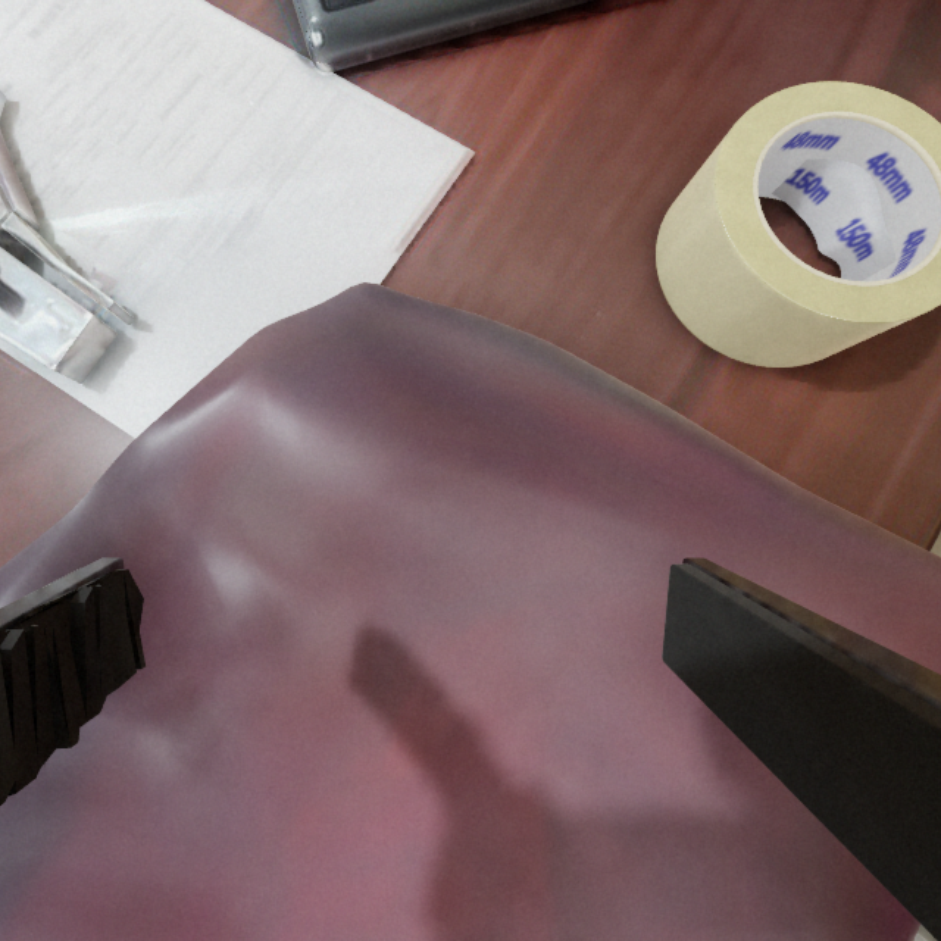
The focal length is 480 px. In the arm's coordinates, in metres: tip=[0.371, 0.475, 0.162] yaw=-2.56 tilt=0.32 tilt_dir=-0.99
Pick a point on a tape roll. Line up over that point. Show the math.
Tape roll: pixel (922, 206)
Where the gripper would land: (403, 584)
Offset right in the picture ≈ 0.221 m
Offset up in the picture ≈ 0.155 m
Picture right, in the arm's axes = (cos(yaw), sin(yaw)) = (cos(-2.56), sin(-2.56)) = (-0.836, -0.549)
Picture up, in the arm's axes = (-sin(yaw), cos(yaw)) = (0.549, -0.836)
Move = offset right × picture right + offset up × picture up = 0.221 × (-0.836, -0.549) + 0.155 × (0.549, -0.836) = (-0.100, -0.251) m
Goal = tip + move = (0.371, 0.475) + (-0.100, -0.251) = (0.271, 0.224) m
Distance to move = √((-0.100)² + (-0.251)²) = 0.270 m
Already lined up (within 0.02 m)? 0.270 ≥ 0.02, so no
